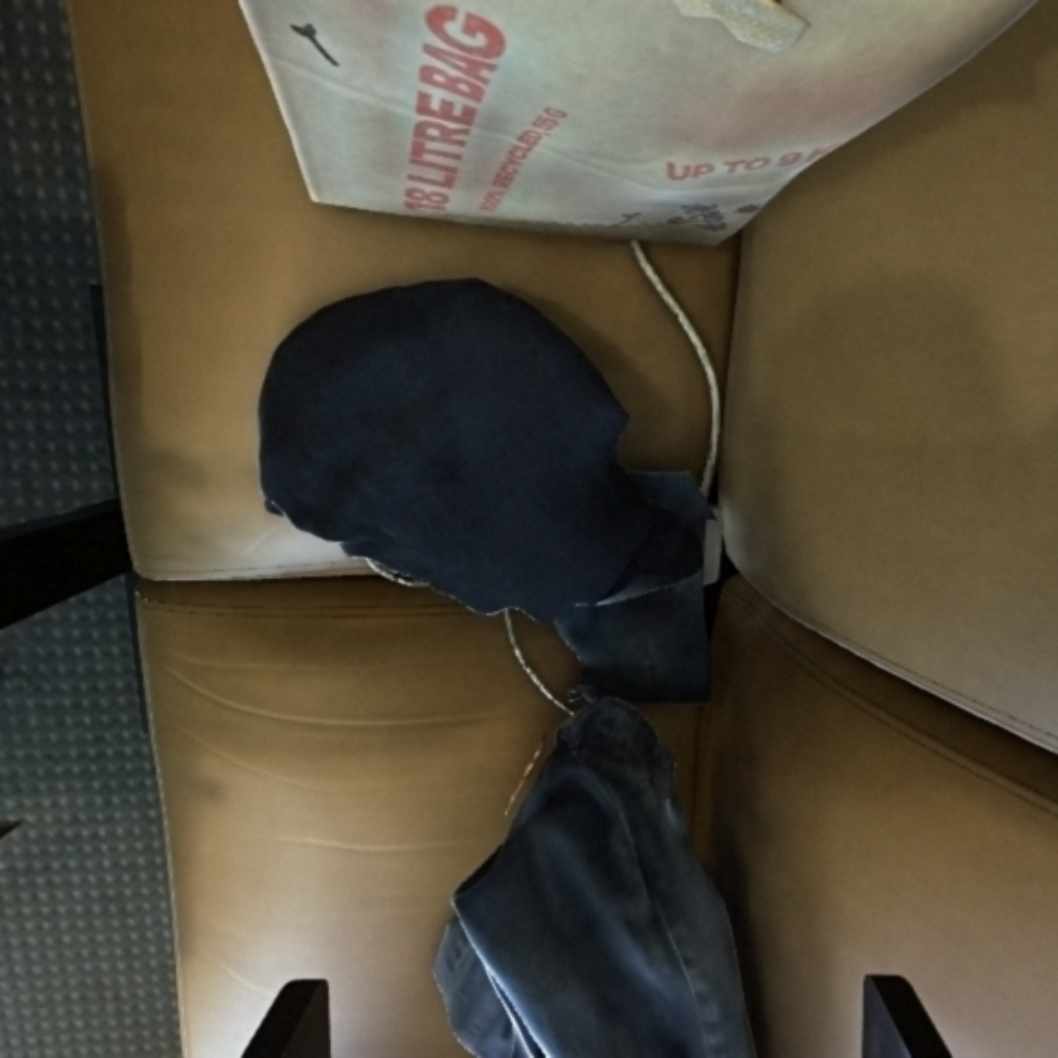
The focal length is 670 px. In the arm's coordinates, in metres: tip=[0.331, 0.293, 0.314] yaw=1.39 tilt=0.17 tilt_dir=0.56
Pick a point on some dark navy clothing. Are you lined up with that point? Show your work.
Dark navy clothing: at (474, 397)
Spot straight below the gripper: (541, 535)
Error right in the image: about -0.043 m
Error up in the image: about 0.099 m
Image right, in the arm's axes = (cos(yaw), sin(yaw)) = (cos(1.39), sin(1.39)) = (0.180, 0.984)
Image up, in the arm's axes = (-sin(yaw), cos(yaw)) = (-0.984, 0.180)
Move = error right * image right + error up * image up = -0.043 * (0.180, 0.984) + 0.099 * (-0.984, 0.180) = (-0.105, -0.024) m
Target = tip + move = (0.331, 0.293) + (-0.105, -0.024) = (0.226, 0.269) m
Distance to move = sqrt((-0.105)^2 + (-0.024)^2) = 0.108 m
Lined up (within 0.02 m)? 0.108 >= 0.02, so no
